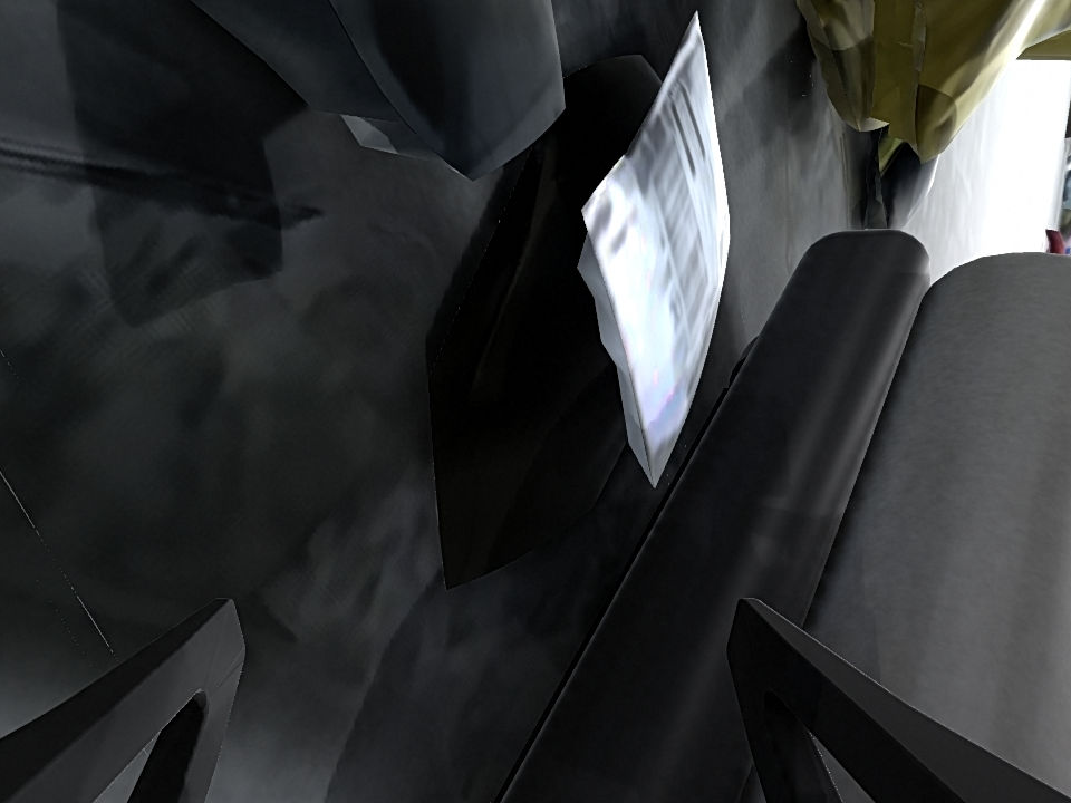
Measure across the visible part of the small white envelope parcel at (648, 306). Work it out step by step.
Physical size ≈ 15.1 cm
Endpoints: (637, 459), (667, 72)
Size in the image = √((667 - 637)² + (459 - 72)²) = 388 px
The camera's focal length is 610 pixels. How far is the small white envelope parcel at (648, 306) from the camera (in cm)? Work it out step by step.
Depth = focal length × physical size / size in the image = 610 × 15.1 / 388 = 23.7 cm
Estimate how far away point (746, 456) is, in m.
0.271
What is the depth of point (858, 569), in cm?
22.9
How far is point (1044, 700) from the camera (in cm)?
18.2
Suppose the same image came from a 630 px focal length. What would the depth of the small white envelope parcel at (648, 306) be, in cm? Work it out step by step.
Depth = focal length × physical size / size in the image = 630 × 15.1 / 388 = 24.5 cm
